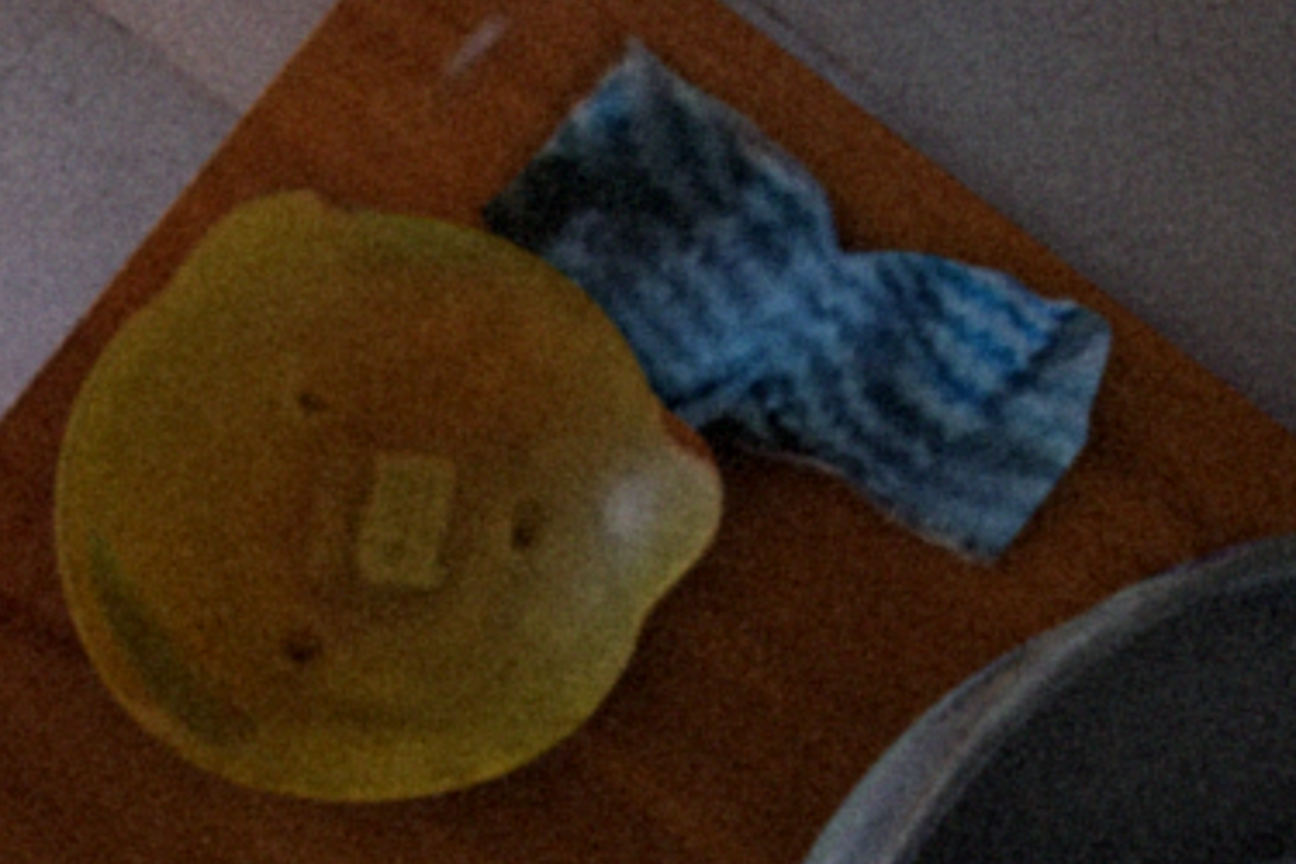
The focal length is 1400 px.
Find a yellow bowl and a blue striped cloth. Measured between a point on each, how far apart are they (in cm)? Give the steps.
Yellow bowl: at (478, 444), depth ~ 48.9 cm
Blue striped cloth: at (755, 260), depth ~ 50.2 cm
Difference in the image plane ~ 11.9 cm
Depth difference = 50.2 - 48.9 = 1.3 cm
Straight-line distance = sqrt(difference in the image plane**2 + depth difference**2) = sqrt(11.9**2 + 1.3**2) = 12.0 cm
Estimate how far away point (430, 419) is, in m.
0.488
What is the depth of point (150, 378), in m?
0.441
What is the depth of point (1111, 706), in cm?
38.9
